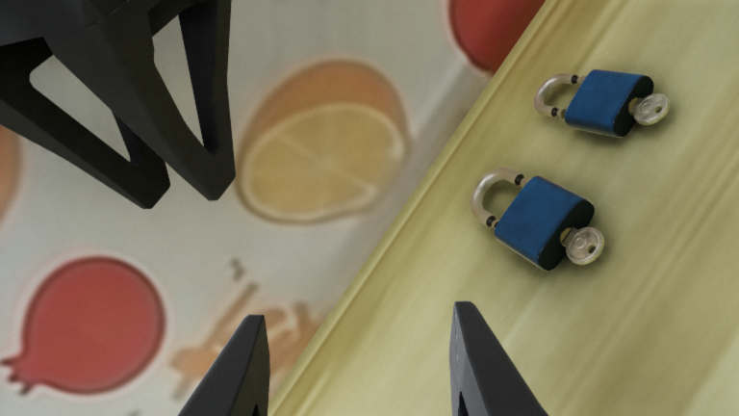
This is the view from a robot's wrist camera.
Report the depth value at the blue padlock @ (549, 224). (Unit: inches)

I'd estimate 12.6 in.

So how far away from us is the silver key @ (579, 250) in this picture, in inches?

I'd say 12.2 in.

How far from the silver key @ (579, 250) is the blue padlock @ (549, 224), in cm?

Somewhere around 1.7 cm.

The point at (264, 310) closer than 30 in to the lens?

Yes.

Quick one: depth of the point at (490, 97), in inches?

16.4 in, roughly.

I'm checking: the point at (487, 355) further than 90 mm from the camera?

Yes.

